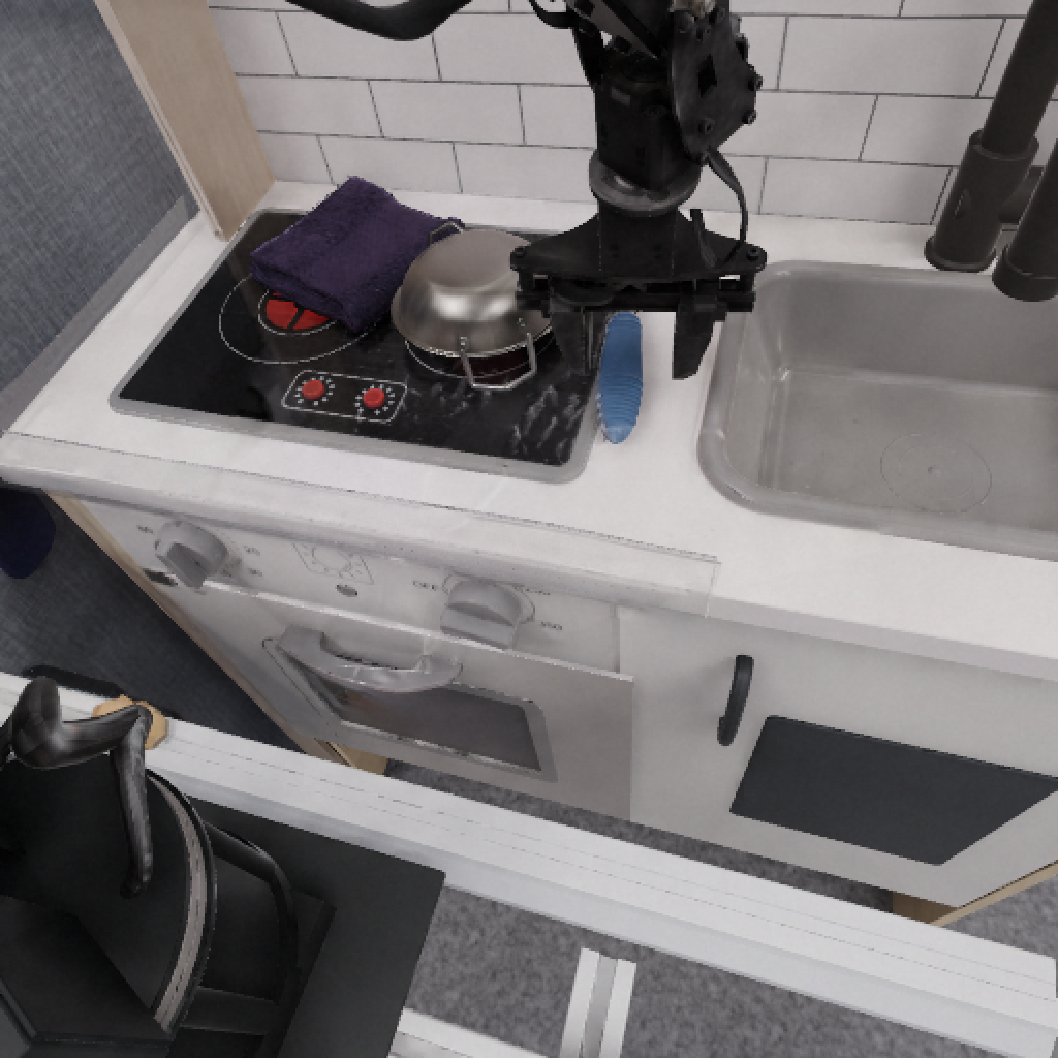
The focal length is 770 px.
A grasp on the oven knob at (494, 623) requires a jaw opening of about 1.5 in.
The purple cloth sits 17.8 in from the camera.
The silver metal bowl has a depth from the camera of 15.6 in.
